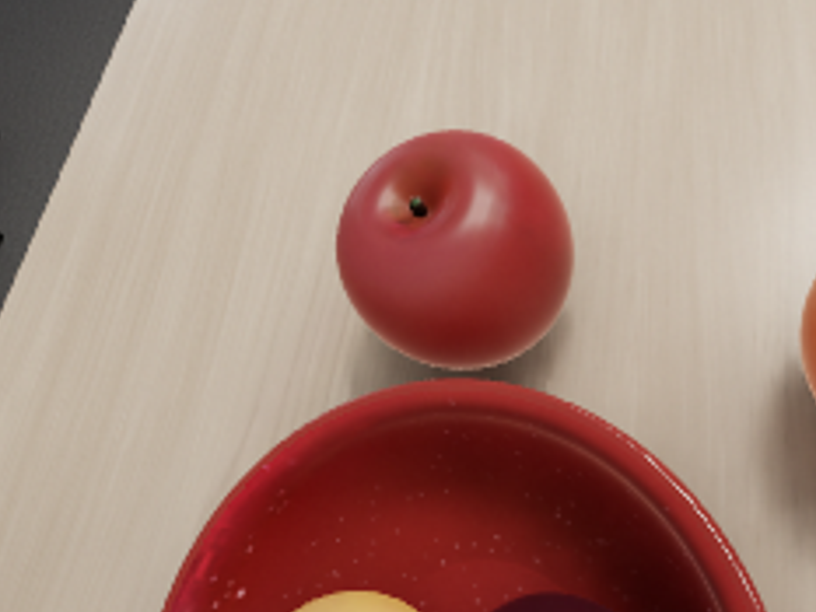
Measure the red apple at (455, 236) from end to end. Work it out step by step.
Physical size ≈ 7.3 cm
Edge pixels: (455, 129), (455, 370)
Size in pixels = 370 - 129 = 241 px
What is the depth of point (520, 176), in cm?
20.6
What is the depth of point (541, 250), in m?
0.20
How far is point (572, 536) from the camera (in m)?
0.22
